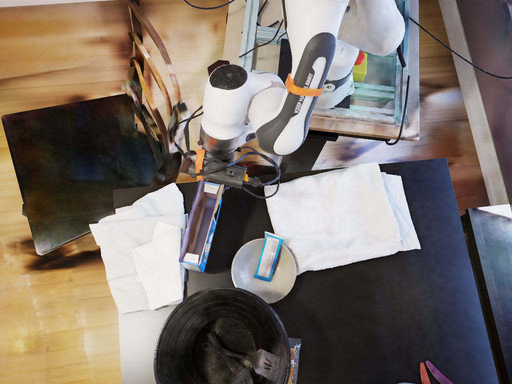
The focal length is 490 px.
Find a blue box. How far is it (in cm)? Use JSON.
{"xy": [193, 240], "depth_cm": 119.0}
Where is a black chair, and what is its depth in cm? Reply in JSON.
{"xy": [100, 143], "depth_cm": 167.4}
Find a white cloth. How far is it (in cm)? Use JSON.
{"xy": [117, 241], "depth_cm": 126.4}
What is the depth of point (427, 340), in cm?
126.8
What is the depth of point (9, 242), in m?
2.012
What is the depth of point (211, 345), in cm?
120.4
